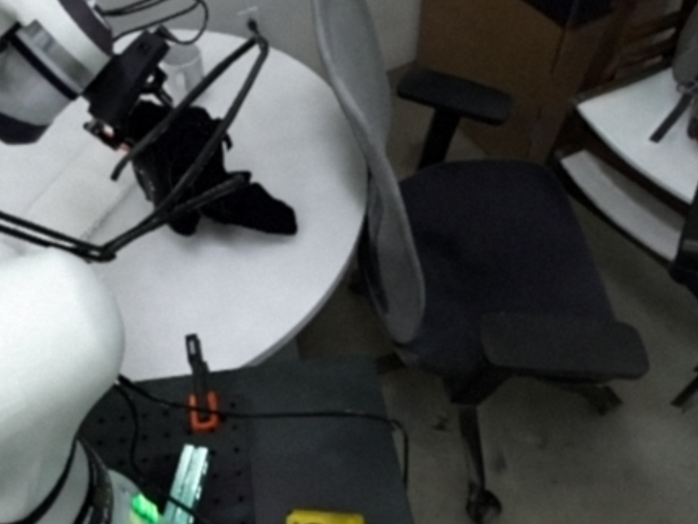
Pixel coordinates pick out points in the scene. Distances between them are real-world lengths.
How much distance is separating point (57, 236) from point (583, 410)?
1.579m

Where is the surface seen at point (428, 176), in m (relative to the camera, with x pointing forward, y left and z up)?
(1.528, -0.154, 0.194)

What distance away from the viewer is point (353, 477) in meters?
0.738

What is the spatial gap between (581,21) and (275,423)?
1.353 metres

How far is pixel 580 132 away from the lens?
62.64 inches

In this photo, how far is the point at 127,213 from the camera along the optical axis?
1.125 meters

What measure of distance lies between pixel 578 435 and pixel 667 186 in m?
0.634

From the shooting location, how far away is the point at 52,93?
666 millimetres

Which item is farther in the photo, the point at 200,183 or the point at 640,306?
the point at 640,306

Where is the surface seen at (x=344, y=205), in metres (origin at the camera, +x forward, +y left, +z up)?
(1.143, 0.021, 0.098)

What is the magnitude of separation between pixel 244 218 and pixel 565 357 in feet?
1.725

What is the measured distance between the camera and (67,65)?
658mm

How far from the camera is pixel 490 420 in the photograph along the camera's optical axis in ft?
5.686

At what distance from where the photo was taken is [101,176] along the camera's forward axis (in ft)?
3.823

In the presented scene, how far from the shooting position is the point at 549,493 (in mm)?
1644

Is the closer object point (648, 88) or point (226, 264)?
point (226, 264)

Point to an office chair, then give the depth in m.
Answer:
(456, 314), 1.340 m
